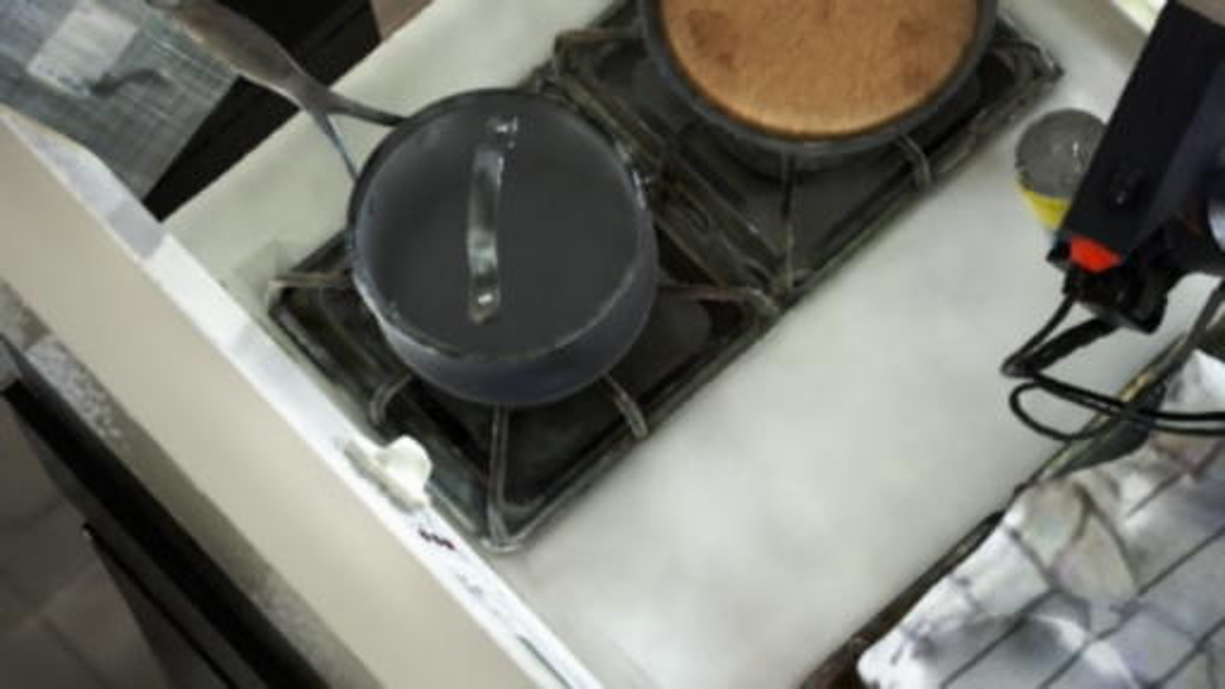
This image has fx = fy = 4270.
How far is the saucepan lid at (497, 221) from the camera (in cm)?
240.5
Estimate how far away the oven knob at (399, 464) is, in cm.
226.1
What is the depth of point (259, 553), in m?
2.145
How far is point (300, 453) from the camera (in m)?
2.144
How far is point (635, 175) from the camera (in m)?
2.349
